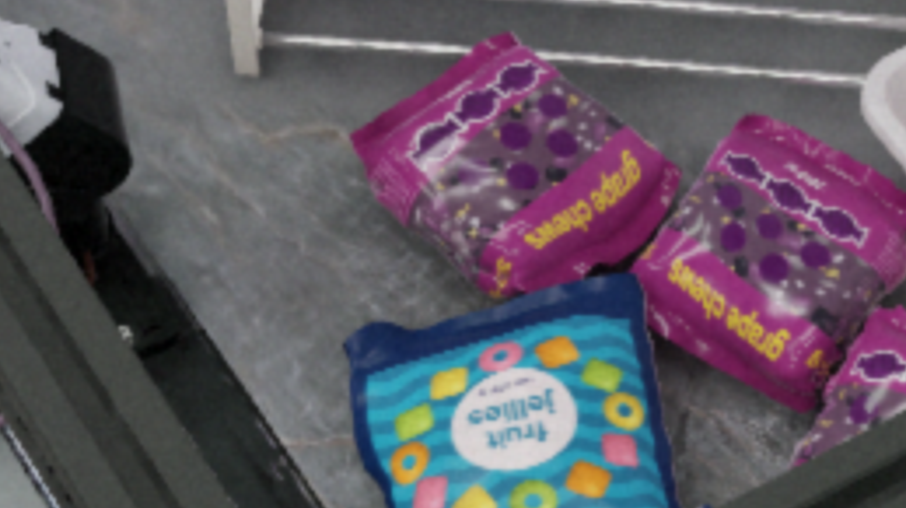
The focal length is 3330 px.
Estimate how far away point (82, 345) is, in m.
0.799
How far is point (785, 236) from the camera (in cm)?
198.5
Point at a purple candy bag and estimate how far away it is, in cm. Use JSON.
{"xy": [585, 201], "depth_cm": 200.7}
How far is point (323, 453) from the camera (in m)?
1.958
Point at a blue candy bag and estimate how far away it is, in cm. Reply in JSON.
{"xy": [564, 425], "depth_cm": 190.9}
